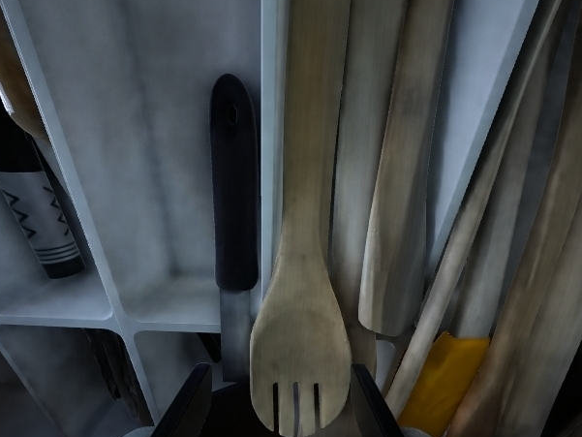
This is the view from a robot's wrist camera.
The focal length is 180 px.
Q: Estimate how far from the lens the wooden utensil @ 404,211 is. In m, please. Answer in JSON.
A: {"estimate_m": 0.092}
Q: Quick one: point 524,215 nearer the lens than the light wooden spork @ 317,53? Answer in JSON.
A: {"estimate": false}
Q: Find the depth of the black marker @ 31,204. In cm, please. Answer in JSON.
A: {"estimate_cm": 11.6}
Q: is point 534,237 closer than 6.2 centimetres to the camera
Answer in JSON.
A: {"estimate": false}
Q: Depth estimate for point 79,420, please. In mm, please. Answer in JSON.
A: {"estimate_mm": 176}
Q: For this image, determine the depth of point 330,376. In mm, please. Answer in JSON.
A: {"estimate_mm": 107}
